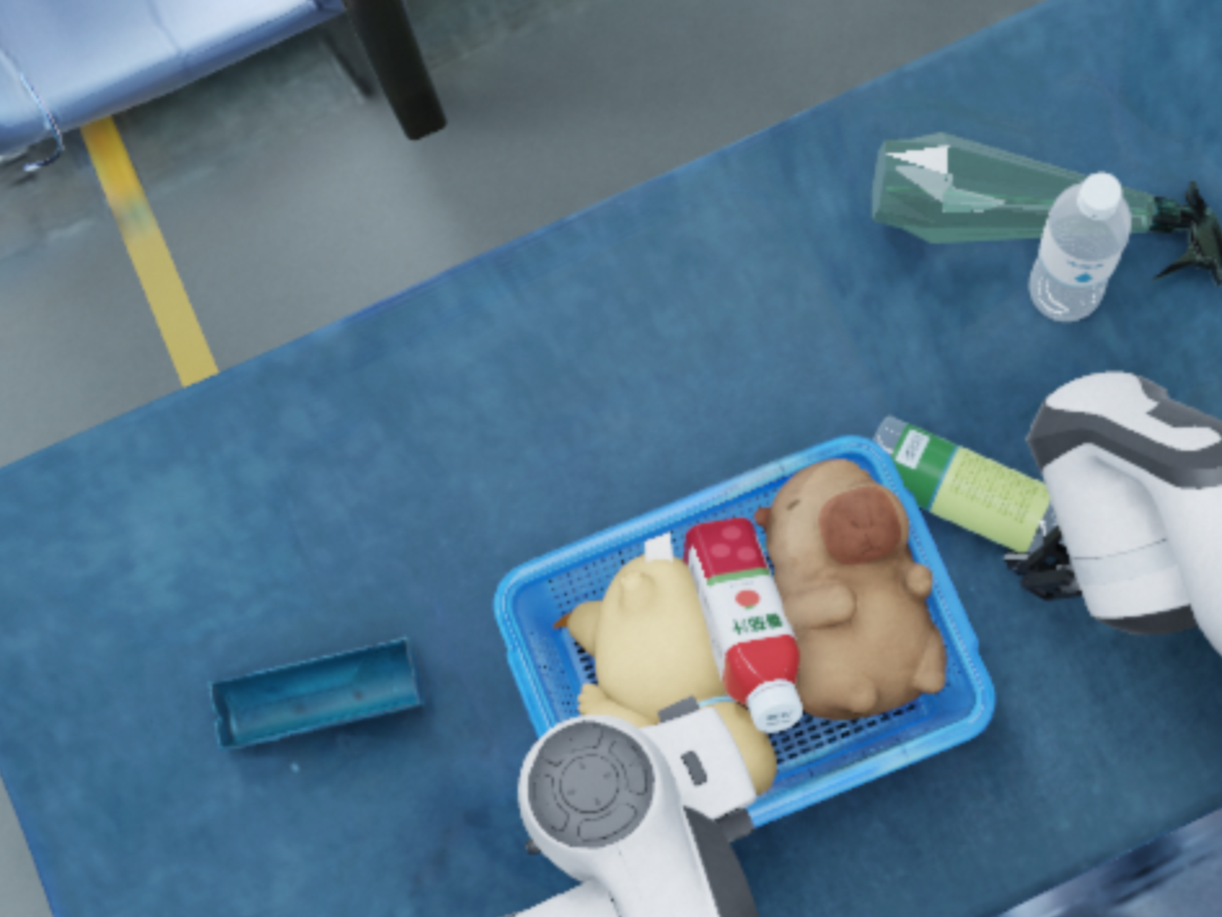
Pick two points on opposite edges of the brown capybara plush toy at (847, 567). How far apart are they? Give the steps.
True size ≈ 20.4 cm
Edge pixels: (822, 461), (883, 712)
Apparent size = √((883 − 822)² + (712 − 461)²) = 258 px
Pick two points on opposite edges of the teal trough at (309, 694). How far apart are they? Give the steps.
True size ≈ 17.8 cm
Edge pixels: (214, 717), (418, 670)
Apparent size = √((418 − 214)² + (717 − 670)²) = 209 px
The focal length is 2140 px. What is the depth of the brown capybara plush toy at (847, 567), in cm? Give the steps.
Distance from the camera = focal length × true size ÷ apparent size = 2140 × 20.4 ÷ 258 = 169.2 cm
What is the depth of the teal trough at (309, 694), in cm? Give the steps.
Distance from the camera = focal length × true size ÷ apparent size = 2140 × 17.8 ÷ 209 = 182.3 cm
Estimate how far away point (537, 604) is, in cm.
176.6
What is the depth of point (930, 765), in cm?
177.5
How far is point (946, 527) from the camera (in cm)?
182.5
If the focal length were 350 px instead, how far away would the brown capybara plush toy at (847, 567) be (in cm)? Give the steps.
Distance from the camera = focal length × true size ÷ apparent size = 350 × 20.4 ÷ 258 = 27.7 cm
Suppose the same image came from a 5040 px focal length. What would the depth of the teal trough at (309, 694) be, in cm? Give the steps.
Distance from the camera = focal length × true size ÷ apparent size = 5040 × 17.8 ÷ 209 = 429.2 cm
